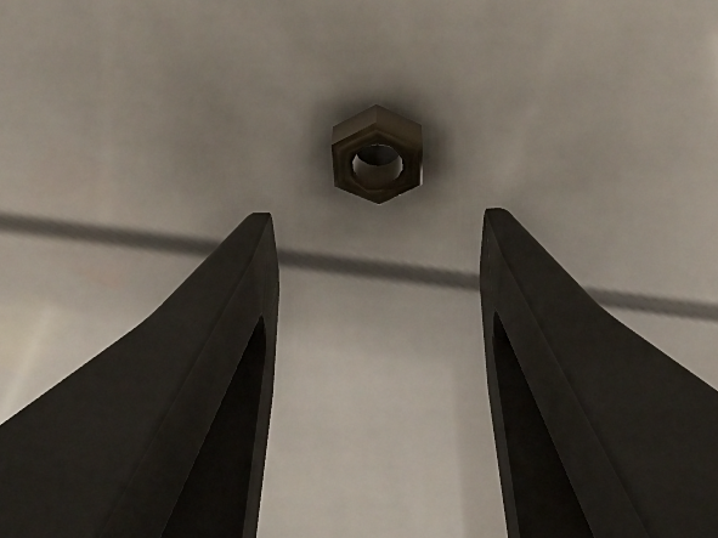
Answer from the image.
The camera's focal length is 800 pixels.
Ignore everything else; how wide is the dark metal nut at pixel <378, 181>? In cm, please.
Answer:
1.3 centimetres
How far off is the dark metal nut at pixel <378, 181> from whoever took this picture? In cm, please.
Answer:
11.7 centimetres
